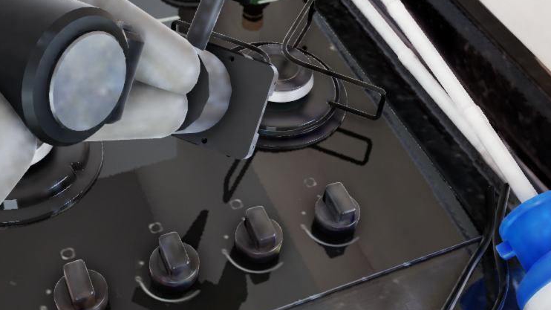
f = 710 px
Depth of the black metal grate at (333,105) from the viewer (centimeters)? Approximately 67 cm
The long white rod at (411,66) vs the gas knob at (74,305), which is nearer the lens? The gas knob
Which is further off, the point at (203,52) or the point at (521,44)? The point at (521,44)
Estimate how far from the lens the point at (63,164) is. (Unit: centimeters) Approximately 59 cm
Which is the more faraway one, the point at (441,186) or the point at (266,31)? The point at (266,31)
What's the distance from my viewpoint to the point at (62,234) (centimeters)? Approximately 57 cm
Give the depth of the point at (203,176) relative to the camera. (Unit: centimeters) Approximately 62 cm
